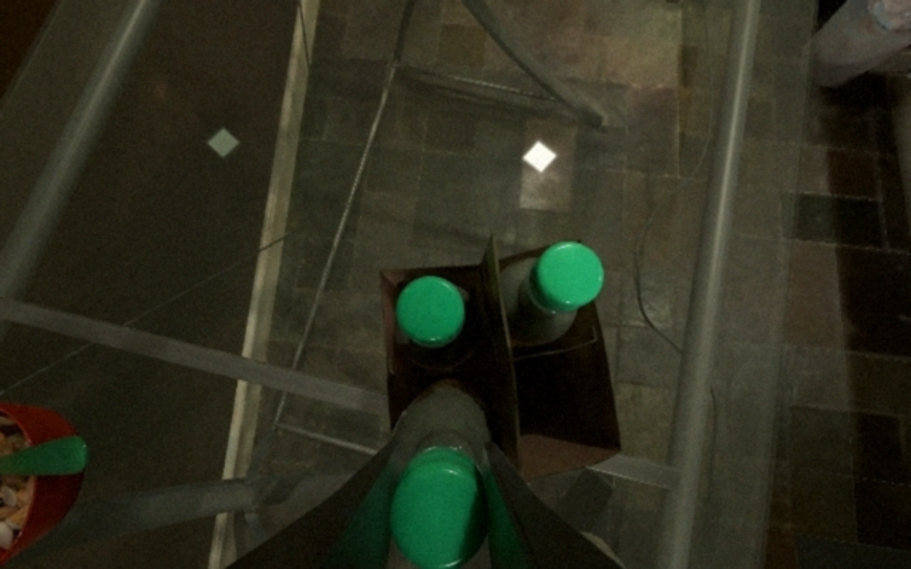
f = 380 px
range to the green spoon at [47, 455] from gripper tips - 0.28 metres.
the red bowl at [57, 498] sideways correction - 0.27 metres left.
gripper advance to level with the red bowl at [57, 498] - 0.06 metres.
